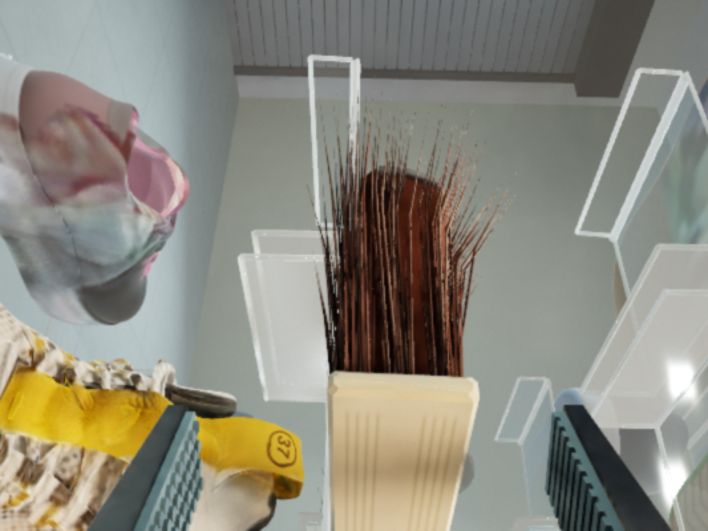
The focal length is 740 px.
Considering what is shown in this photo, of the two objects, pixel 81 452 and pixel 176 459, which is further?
pixel 81 452

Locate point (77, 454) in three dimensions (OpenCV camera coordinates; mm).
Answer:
(-100, 68, 269)

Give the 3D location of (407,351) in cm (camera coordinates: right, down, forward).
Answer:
(1.2, 2.0, 17.3)

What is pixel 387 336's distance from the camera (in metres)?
0.170

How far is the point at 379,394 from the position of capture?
16.0 cm

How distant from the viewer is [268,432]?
292 millimetres

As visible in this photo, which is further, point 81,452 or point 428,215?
point 81,452

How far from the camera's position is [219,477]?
27.6 centimetres

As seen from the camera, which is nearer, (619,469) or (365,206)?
(619,469)

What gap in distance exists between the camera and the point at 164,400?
28.4 cm

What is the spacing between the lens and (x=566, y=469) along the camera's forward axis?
16.2 cm

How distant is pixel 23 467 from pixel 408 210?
0.535ft

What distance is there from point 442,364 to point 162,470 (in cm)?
6.5

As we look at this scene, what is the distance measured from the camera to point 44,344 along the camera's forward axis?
0.879 ft

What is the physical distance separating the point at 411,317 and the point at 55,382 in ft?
0.509

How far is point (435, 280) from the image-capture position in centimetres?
18.0
